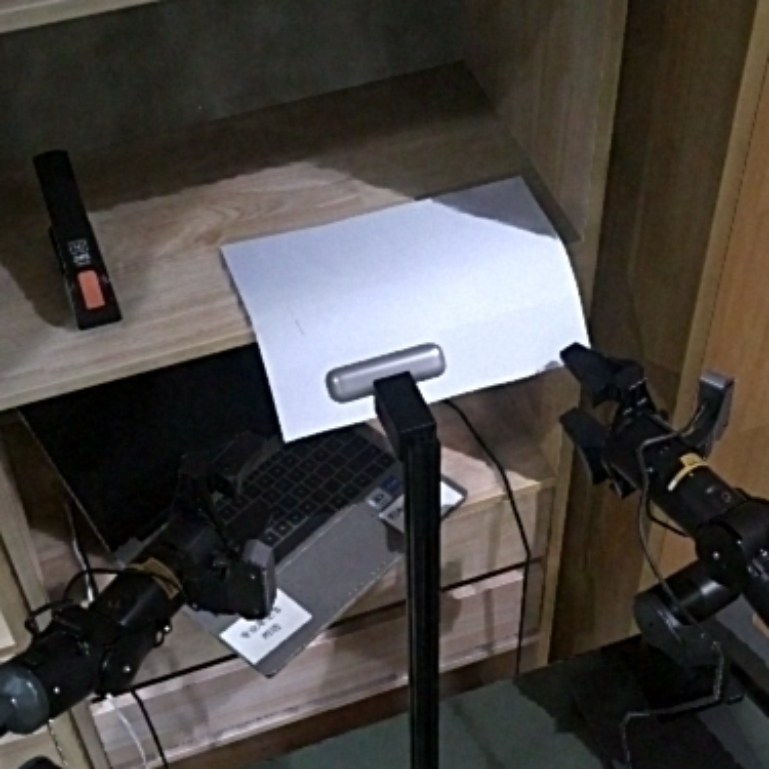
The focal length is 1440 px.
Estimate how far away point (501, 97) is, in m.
1.427
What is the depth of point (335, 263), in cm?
131.3
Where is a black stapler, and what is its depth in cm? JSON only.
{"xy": [83, 263], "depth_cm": 123.7}
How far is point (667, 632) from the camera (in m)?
1.329
